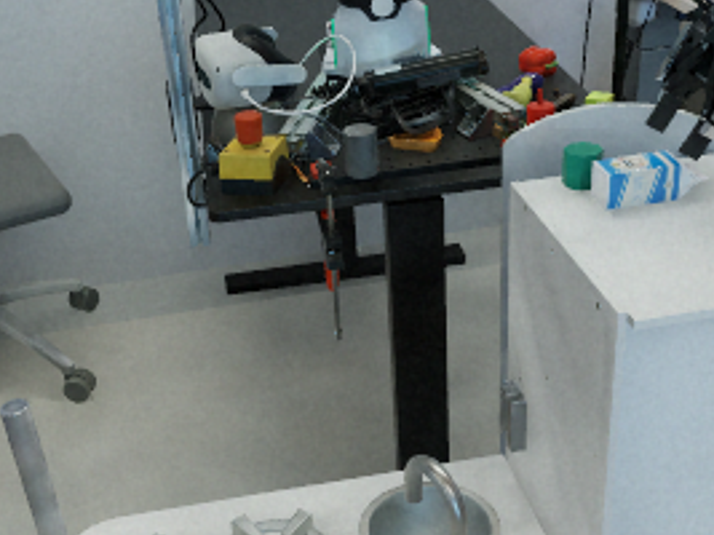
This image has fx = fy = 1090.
How far away does the yellow button box at (266, 172) sit from the point where this was shot? (Unit: meters) Reply in plain English. Measured from the camera, the yellow button box at (266, 172) is 1.5m away.
I'd like to know the distance between the headset at (217, 68) and the black cylinder at (471, 68). (Unit: meters) Reply in plain English. Measured in 3D, the distance from the headset at (217, 68) to the black cylinder at (471, 68) is 0.4m.
distance camera the black cylinder at (471, 68)
(Unit: meters) Reply in plain English. The z-distance from the camera to the black cylinder at (471, 68) is 1.6m.
From the camera's point of view, is the headset at (217, 68) more than 1.2m away? (yes/no) Yes
In this picture, how far from the camera is point (667, 68)? (Unit: meters) Reply in plain English. Along the camera's viewing axis, point (667, 68) is 1.1m out.
Between point (421, 434) and point (308, 351), which is at greater depth? Reply in plain English. Between point (421, 434) and point (308, 351), the more distant from the lens is point (308, 351).
depth from camera for point (260, 6)
(Unit: meters) Reply in plain English. The range from the camera to point (260, 6) is 2.4m.
How far is point (391, 252) from where the picture was taken? (Unit: meters) Reply in plain English. Point (391, 252) lies at roughly 1.6m from the camera.
